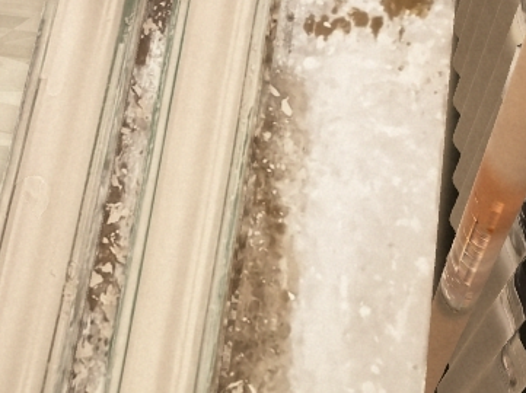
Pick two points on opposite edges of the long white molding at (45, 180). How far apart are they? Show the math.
True size ≈ 12.5 cm
Opposite edges: (4, 170), (107, 195)
Apparent size = √((107 − 4)² + (195 − 170)²) = 106 px
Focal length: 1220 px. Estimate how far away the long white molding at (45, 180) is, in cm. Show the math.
Depth = focal length × true size ÷ apparent size = 1220 × 12.5 ÷ 106 = 143.9 cm
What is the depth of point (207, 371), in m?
1.35
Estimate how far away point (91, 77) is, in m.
1.47
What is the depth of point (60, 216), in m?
1.41
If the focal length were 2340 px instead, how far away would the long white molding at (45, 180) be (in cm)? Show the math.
Depth = focal length × true size ÷ apparent size = 2340 × 12.5 ÷ 106 = 275.9 cm
